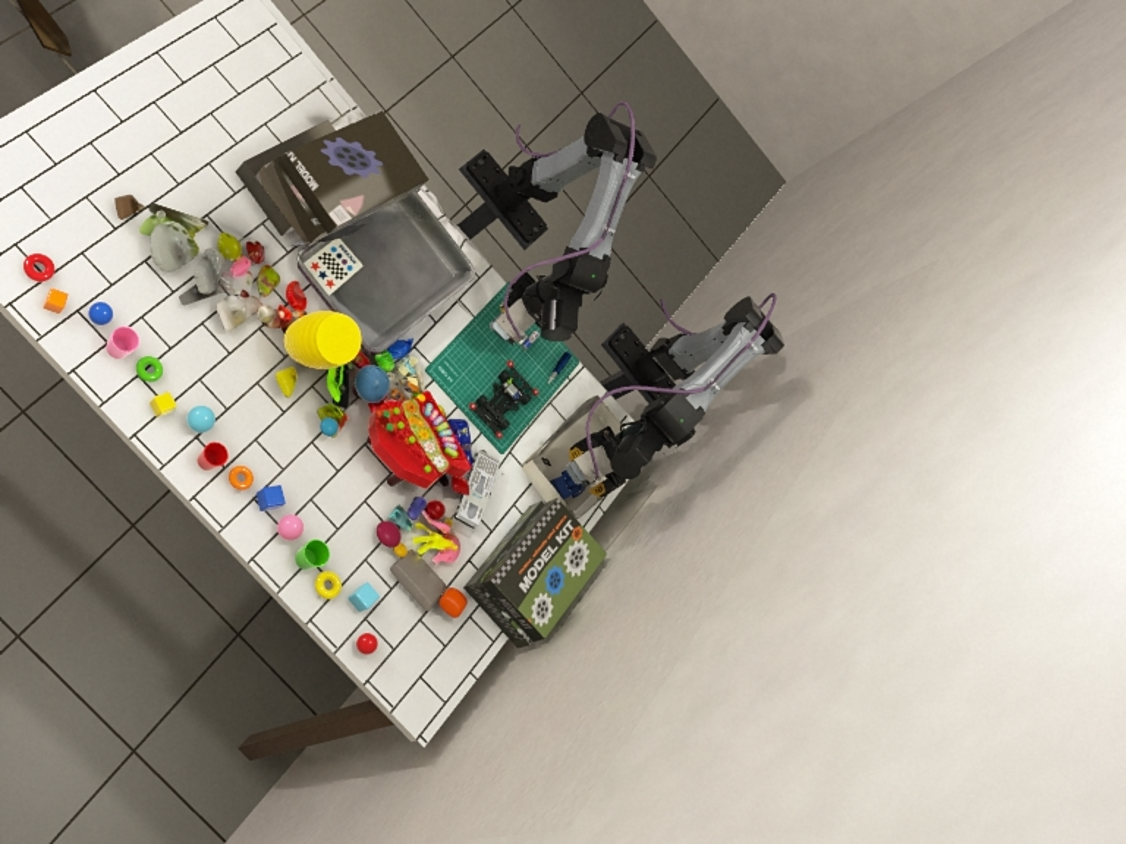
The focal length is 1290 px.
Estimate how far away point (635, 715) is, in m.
1.78
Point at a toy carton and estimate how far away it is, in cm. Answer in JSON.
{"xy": [342, 170], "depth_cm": 223.1}
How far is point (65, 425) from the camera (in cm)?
277.0
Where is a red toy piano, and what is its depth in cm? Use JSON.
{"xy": [417, 424], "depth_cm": 227.9}
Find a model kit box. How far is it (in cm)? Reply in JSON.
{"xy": [550, 582], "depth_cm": 232.3}
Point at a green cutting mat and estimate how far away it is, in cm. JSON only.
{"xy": [466, 381], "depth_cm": 244.7}
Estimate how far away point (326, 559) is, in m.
2.13
